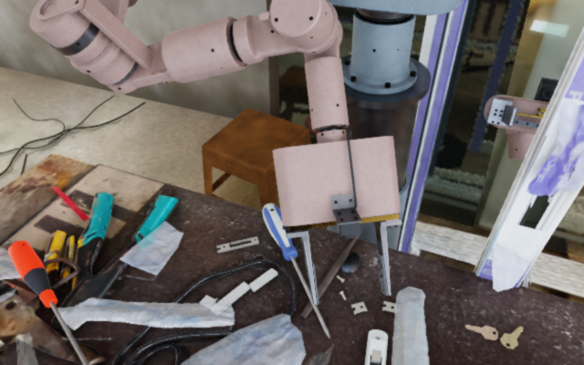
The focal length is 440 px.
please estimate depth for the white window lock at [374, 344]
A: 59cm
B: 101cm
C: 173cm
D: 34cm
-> A
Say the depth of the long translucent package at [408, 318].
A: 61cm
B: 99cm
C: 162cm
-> A
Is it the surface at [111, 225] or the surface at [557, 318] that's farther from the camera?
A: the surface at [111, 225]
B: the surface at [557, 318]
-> A
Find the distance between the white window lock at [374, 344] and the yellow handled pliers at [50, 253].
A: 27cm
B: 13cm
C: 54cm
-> C
